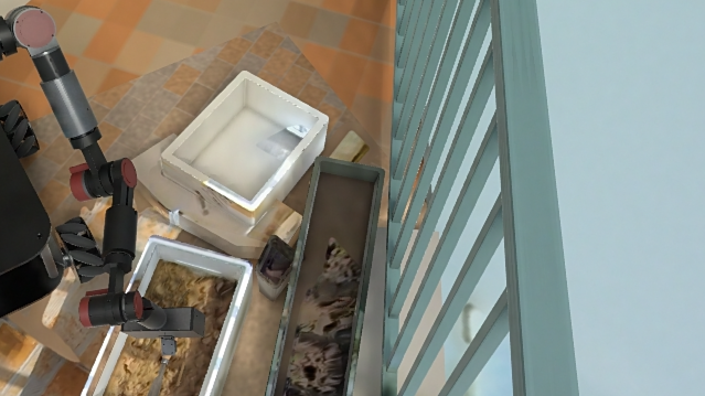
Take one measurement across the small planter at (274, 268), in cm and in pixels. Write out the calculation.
Real size ≈ 14.1 cm
Endpoints: (262, 293), (287, 243)
Apparent size = √((287 − 262)² + (293 − 243)²) = 56 px
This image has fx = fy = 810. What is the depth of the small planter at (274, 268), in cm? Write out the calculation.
Distance = focal length × real size ÷ apparent size = 810 × 14.1 ÷ 56 = 203.9 cm
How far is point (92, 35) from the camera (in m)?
2.409
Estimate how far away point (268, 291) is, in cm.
190.8
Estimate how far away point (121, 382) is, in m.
1.711
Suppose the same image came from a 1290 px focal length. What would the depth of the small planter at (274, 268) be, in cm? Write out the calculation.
Distance = focal length × real size ÷ apparent size = 1290 × 14.1 ÷ 56 = 324.8 cm
